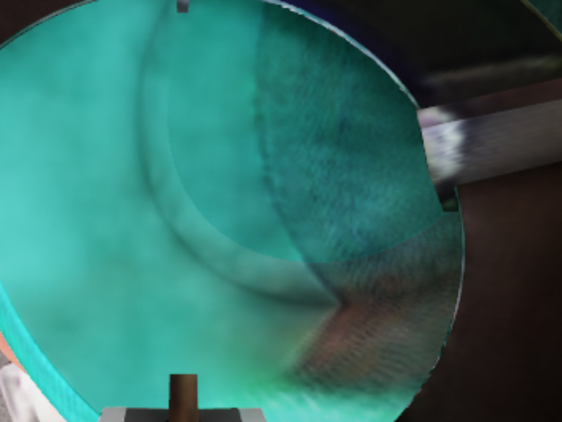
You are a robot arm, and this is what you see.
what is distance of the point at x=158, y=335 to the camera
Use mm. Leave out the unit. 168
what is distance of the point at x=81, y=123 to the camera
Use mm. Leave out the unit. 185
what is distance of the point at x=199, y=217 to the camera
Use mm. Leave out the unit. 216
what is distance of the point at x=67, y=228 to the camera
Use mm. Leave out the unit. 166
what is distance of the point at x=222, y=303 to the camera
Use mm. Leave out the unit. 202
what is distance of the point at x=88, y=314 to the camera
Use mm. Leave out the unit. 152
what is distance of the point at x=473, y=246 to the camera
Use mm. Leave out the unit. 132
